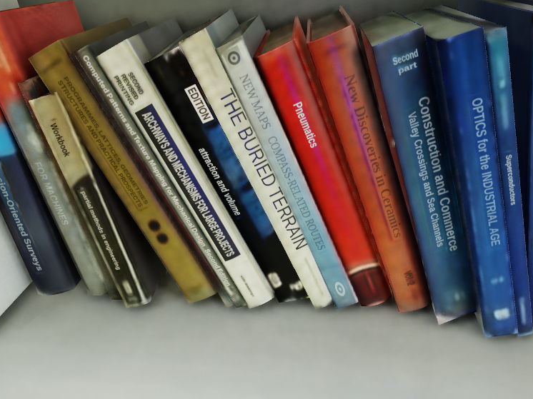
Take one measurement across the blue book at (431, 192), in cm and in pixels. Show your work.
Physical size: about 24.7 cm
Opposite edges: (388, 12), (462, 316)
Apparent size = sqrt((462 - 388)^2 + (316 - 12)^2) = 313 px
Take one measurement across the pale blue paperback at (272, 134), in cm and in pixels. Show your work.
Physical size: about 19.9 cm
Opposite edges: (236, 27), (319, 271)
Apparent size = sqrt((319 - 236)^2 + (271 - 27)^2) = 258 px
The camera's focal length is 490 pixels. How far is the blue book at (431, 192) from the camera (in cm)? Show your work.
Distance = focal length * physical size / apparent size = 490 * 24.7 / 313 = 38.7 cm
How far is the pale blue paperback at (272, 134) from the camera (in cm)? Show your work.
Distance = focal length * physical size / apparent size = 490 * 19.9 / 258 = 37.8 cm
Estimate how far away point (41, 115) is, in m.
0.36
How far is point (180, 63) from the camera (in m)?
0.34
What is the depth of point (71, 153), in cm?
37.2
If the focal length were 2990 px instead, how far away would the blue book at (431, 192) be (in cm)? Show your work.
Distance = focal length * physical size / apparent size = 2990 * 24.7 / 313 = 236.0 cm
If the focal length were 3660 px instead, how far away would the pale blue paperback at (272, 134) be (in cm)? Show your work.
Distance = focal length * physical size / apparent size = 3660 * 19.9 / 258 = 282.3 cm
